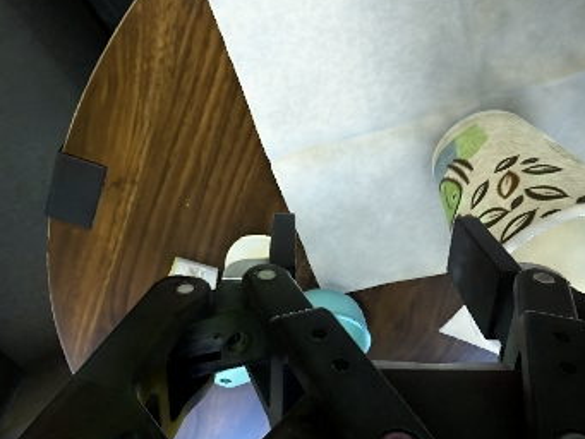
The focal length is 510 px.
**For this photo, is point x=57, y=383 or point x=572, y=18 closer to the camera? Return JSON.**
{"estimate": "point x=572, y=18"}

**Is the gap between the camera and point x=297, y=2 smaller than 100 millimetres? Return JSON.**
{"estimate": false}

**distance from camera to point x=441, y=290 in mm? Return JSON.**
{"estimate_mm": 363}

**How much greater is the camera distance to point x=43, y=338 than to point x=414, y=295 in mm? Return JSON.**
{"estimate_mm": 936}

